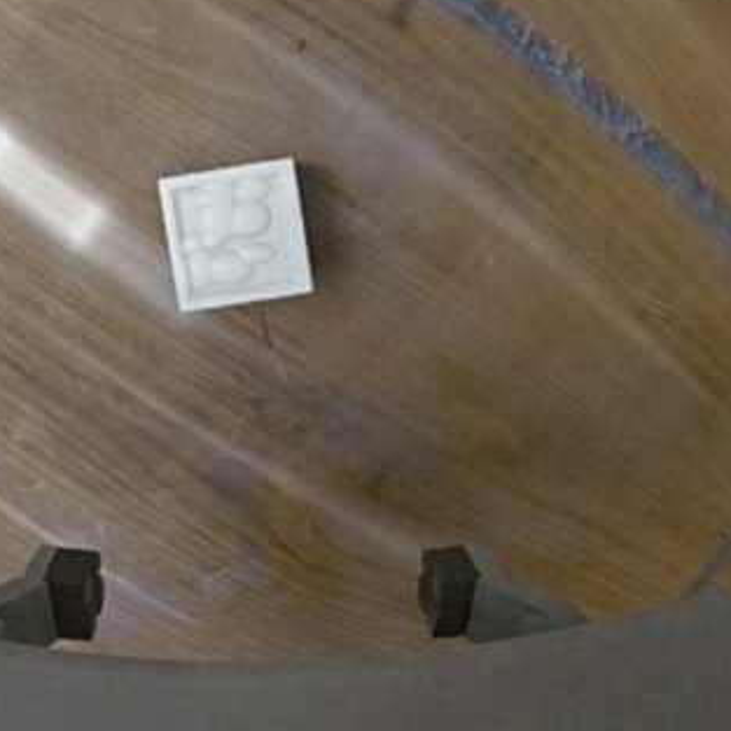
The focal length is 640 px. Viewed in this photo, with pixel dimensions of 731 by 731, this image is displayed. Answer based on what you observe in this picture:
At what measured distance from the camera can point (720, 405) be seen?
382mm

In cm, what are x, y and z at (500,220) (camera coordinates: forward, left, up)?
(31.5, -7.0, 7.1)

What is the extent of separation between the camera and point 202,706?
88 mm

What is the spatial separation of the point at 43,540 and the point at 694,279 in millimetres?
405

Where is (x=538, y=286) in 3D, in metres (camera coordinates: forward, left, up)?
(0.330, -0.092, 0.039)

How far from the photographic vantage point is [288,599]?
359 millimetres

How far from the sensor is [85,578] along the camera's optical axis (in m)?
0.129

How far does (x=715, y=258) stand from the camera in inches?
13.79

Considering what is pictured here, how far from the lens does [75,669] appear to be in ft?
0.296

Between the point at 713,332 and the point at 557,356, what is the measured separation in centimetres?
11.6

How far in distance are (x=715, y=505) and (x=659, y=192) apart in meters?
0.227

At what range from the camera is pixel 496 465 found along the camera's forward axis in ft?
1.170

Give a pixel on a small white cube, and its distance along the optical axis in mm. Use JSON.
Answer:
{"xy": [255, 255], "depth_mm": 242}

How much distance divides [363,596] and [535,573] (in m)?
0.110

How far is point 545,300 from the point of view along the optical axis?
0.333m
